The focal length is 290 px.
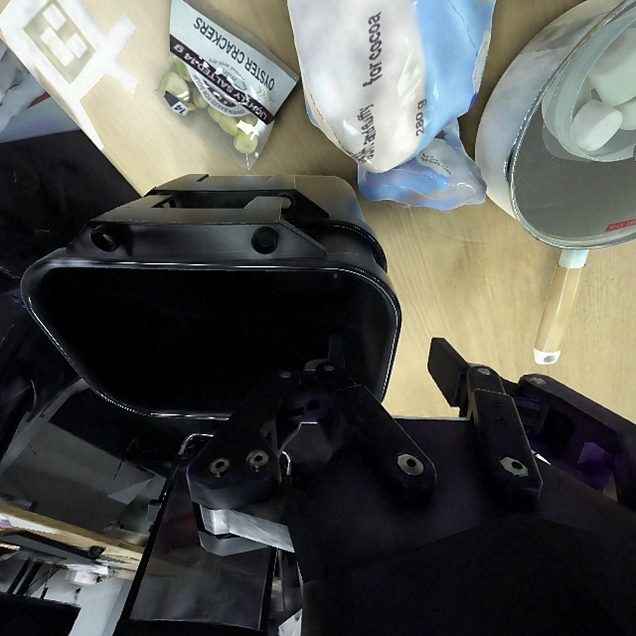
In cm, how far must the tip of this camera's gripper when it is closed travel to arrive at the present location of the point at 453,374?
4.5

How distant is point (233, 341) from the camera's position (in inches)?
10.11

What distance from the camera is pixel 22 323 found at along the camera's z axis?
0.712 metres

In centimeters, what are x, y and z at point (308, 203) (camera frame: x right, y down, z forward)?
(-0.5, -6.4, 16.0)

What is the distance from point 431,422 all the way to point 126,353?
214mm

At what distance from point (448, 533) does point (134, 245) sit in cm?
14.7

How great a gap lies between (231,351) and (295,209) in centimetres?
13.9

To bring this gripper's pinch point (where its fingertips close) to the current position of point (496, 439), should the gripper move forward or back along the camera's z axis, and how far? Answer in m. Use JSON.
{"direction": "back", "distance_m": 0.093}

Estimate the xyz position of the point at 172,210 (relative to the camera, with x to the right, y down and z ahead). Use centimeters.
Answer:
(-6.5, -4.8, 12.8)

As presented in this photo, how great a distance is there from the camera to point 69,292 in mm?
165

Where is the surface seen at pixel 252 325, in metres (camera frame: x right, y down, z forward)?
(-0.062, 0.007, 0.273)

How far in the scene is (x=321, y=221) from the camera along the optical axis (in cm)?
16.3

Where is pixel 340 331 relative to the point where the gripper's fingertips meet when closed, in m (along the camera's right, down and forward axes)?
(-0.019, -0.006, 0.091)

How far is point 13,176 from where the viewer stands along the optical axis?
1.029 meters

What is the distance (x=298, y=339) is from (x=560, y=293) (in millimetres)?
266

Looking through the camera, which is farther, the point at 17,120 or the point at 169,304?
the point at 17,120

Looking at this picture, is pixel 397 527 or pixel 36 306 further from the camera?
pixel 36 306

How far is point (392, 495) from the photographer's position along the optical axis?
0.227 feet

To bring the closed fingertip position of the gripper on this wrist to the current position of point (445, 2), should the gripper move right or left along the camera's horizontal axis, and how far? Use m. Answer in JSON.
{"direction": "right", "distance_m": 0.041}

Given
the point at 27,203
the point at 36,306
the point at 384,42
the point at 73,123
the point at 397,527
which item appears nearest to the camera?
the point at 397,527

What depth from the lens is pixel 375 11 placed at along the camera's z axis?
0.582ft

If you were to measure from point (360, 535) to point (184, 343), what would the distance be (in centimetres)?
23.2

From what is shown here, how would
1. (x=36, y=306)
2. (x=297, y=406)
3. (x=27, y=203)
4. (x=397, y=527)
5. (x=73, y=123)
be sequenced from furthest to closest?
(x=27, y=203) > (x=73, y=123) > (x=36, y=306) > (x=297, y=406) > (x=397, y=527)

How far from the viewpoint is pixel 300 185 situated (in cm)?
25.0

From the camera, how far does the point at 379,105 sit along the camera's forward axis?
19.6cm

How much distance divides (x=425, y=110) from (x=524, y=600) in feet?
0.822

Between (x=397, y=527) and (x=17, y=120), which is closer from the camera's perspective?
(x=397, y=527)
